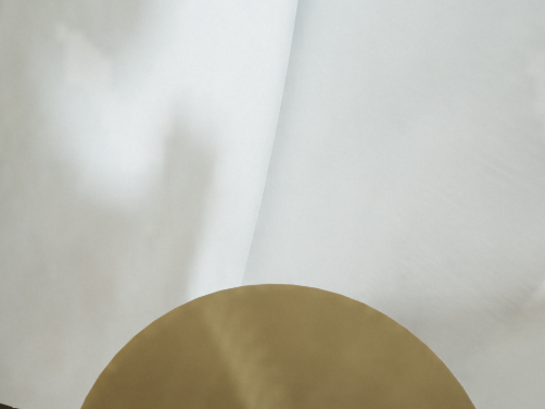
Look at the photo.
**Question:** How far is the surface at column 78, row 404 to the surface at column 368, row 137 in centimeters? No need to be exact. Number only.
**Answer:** 8

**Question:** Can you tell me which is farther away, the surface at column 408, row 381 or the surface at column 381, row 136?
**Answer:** surface at column 381, row 136

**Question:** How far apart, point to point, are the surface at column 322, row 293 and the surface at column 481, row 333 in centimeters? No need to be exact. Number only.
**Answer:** 8

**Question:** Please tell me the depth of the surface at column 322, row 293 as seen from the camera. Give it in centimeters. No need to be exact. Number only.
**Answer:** 8

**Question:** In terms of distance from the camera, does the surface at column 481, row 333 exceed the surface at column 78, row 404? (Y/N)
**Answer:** Y

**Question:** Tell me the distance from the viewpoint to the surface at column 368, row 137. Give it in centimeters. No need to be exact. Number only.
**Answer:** 14

